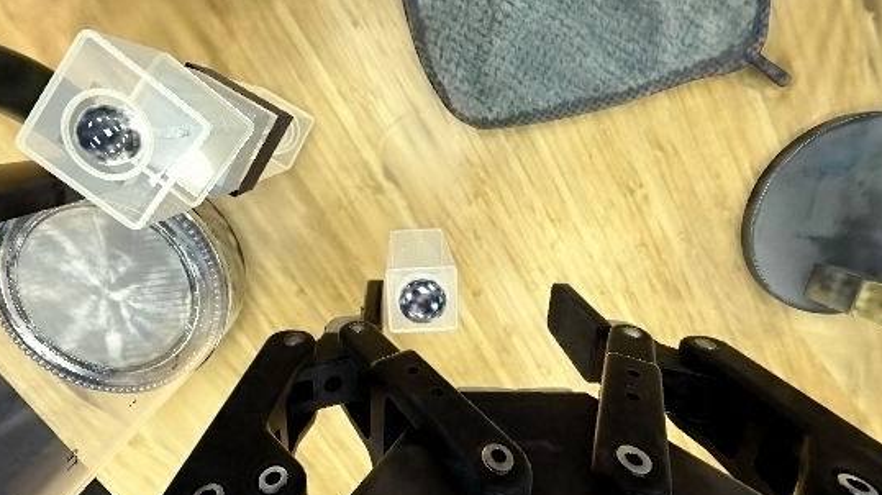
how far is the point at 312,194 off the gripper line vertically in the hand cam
2.5 centimeters up in the wrist view.
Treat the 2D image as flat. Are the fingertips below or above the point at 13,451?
In the 2D image, the fingertips are above the point at 13,451.
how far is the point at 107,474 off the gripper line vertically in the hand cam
22.2 centimeters down in the wrist view.
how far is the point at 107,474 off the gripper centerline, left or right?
For the point at 107,474: 28.2 centimeters left.
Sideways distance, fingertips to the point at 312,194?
Looks like 9.1 centimeters left.
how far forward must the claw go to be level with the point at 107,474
Roughly 11.1 centimeters ahead of the tips.
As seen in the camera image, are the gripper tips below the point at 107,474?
No.
